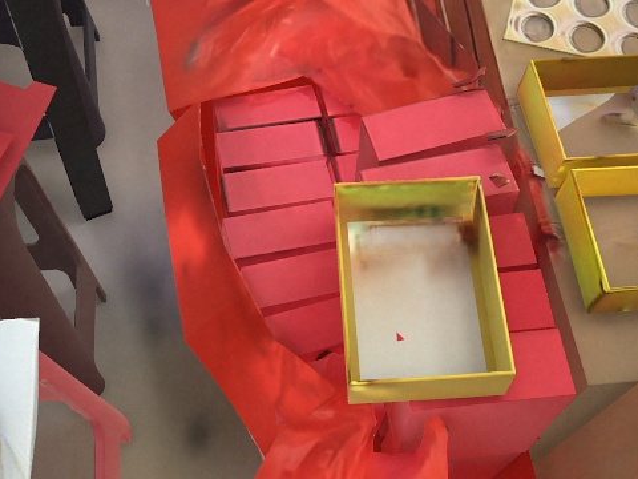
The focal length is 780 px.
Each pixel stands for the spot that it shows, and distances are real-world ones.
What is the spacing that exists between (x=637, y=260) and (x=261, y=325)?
0.36 metres

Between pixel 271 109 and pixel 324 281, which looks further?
pixel 271 109

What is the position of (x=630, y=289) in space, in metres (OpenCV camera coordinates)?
(0.259, 0.041, 0.653)

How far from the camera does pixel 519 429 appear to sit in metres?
0.68

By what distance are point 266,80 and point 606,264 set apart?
459 mm

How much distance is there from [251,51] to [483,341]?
20.43 inches

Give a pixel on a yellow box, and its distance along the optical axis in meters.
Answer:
(437, 273), 0.651 meters

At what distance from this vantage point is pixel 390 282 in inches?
25.52

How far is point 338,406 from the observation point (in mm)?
747

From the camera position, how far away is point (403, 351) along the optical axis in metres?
0.62

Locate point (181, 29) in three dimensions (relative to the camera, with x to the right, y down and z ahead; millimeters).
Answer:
(-192, -293, 1080)

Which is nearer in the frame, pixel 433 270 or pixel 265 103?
pixel 433 270

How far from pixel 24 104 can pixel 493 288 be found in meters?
0.38

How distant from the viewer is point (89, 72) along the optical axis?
3.618 ft

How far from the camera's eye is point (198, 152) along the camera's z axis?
2.928ft

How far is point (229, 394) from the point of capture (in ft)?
2.65

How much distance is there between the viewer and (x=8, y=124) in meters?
0.56

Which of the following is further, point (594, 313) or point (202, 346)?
point (202, 346)
